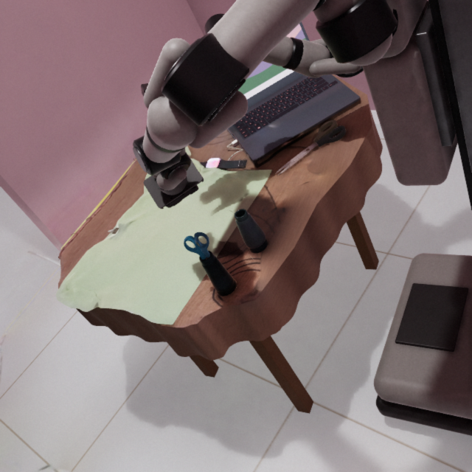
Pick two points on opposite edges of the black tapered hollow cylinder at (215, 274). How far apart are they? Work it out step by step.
True size: about 3.9 cm
Edge pixels: (209, 279), (225, 268)
Size in the image = sqrt((225 - 209)^2 + (279 - 268)^2) = 19 px
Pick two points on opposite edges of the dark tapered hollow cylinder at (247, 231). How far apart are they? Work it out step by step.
True size: about 4.2 cm
Edge pixels: (241, 235), (258, 226)
Size in the image = sqrt((258 - 241)^2 + (235 - 226)^2) = 19 px
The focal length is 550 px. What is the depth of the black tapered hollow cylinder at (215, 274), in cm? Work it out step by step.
Distance from the camera = focal length * true size / size in the image = 550 * 3.9 / 19 = 112.9 cm
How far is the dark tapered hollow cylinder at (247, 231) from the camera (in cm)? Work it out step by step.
Distance from the camera = focal length * true size / size in the image = 550 * 4.2 / 19 = 121.6 cm
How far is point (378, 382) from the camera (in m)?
1.404
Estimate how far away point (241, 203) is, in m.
1.363
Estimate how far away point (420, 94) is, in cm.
88.6
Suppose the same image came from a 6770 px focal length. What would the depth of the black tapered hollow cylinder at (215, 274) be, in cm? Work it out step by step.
Distance from the camera = focal length * true size / size in the image = 6770 * 3.9 / 19 = 1389.6 cm
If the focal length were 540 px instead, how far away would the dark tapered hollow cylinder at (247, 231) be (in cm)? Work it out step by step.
Distance from the camera = focal length * true size / size in the image = 540 * 4.2 / 19 = 119.4 cm
